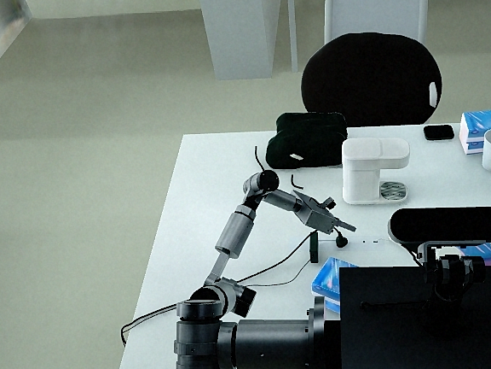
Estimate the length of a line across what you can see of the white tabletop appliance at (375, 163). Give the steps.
Actual size ≈ 21.9 cm
Opposite edges: (375, 138), (375, 204)
Apparent size = 204 − 138 = 66 px
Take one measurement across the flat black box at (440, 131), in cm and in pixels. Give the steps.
Actual size ≈ 10.5 cm
Opposite edges: (423, 133), (453, 131)
Apparent size = √((453 − 423)² + (133 − 131)²) = 30 px
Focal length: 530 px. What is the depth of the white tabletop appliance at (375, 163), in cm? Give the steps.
Depth = focal length × actual size / apparent size = 530 × 21.9 / 66 = 175.9 cm
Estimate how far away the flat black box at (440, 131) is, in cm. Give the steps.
Depth = focal length × actual size / apparent size = 530 × 10.5 / 30 = 185.5 cm
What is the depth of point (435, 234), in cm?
66.6
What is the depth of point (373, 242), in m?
1.613
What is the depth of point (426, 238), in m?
0.666
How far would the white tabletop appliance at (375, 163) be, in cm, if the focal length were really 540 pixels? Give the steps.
Depth = focal length × actual size / apparent size = 540 × 21.9 / 66 = 179.2 cm
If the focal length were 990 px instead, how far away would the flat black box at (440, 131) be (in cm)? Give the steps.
Depth = focal length × actual size / apparent size = 990 × 10.5 / 30 = 346.5 cm
